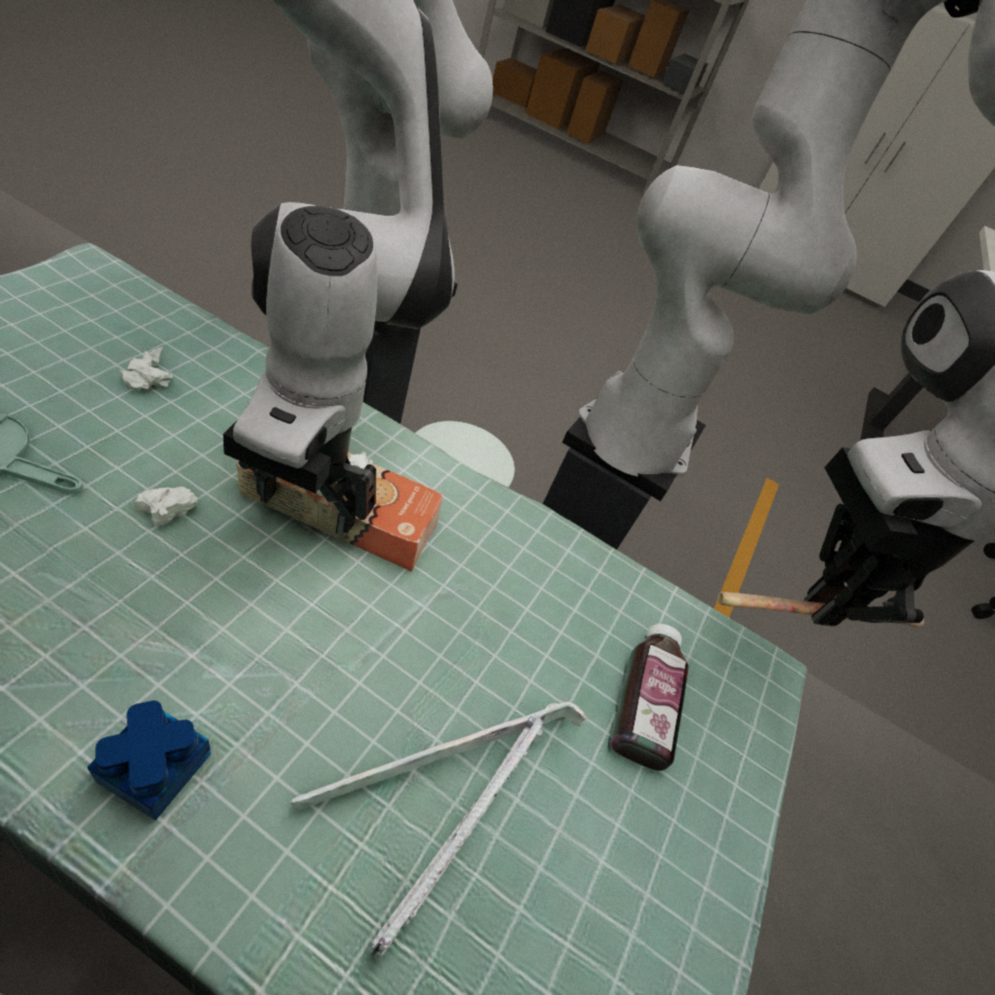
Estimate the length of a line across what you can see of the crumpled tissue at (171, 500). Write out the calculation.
Real span ≈ 5.7 cm
Edges: (144, 512), (191, 492)
Span in the image = √((191 − 144)² + (512 − 492)²) = 51 px
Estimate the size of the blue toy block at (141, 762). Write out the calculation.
Real span ≈ 7.4 cm
Edges: (115, 794), (177, 720)
Span in the image = √((177 − 115)² + (794 − 720)²) = 97 px
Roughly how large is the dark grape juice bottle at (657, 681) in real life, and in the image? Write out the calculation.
Real span ≈ 14.5 cm
Edges: (639, 764), (668, 636)
Span in the image = √((668 − 639)² + (764 − 636)²) = 131 px
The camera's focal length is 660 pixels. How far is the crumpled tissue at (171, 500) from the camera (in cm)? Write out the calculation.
Distance = focal length × real span ÷ span in the image = 660 × 5.7 ÷ 51 = 73.8 cm
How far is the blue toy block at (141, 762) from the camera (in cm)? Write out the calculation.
Distance = focal length × real span ÷ span in the image = 660 × 7.4 ÷ 97 = 50.4 cm
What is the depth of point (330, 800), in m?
0.58
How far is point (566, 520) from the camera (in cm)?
88.9
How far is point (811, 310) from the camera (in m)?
0.77
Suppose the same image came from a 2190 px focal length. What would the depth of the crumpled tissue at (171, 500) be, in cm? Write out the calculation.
Distance = focal length × real span ÷ span in the image = 2190 × 5.7 ÷ 51 = 244.8 cm
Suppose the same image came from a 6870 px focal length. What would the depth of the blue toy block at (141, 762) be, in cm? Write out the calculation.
Distance = focal length × real span ÷ span in the image = 6870 × 7.4 ÷ 97 = 524.1 cm
